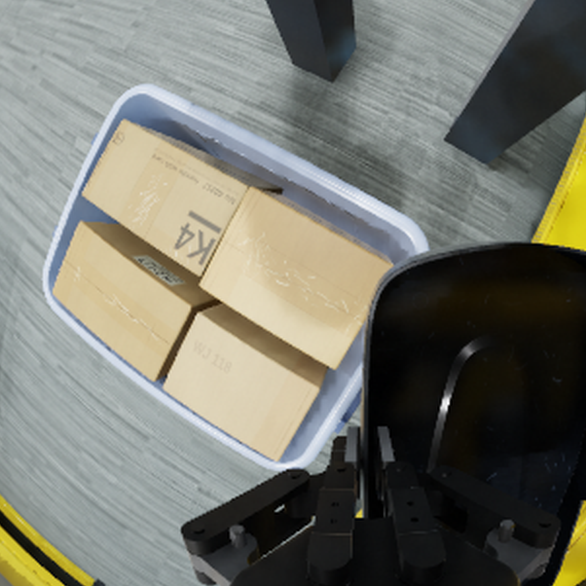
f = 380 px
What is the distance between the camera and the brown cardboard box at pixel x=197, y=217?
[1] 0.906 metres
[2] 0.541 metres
2
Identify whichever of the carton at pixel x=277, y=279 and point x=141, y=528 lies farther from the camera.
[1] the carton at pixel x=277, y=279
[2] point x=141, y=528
2
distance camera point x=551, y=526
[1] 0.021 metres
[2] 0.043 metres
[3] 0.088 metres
3
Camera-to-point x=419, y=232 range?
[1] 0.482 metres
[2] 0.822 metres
1
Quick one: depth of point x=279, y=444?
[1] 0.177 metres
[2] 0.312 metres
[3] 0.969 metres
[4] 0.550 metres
4
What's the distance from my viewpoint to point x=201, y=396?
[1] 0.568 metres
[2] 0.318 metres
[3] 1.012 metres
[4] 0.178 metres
1
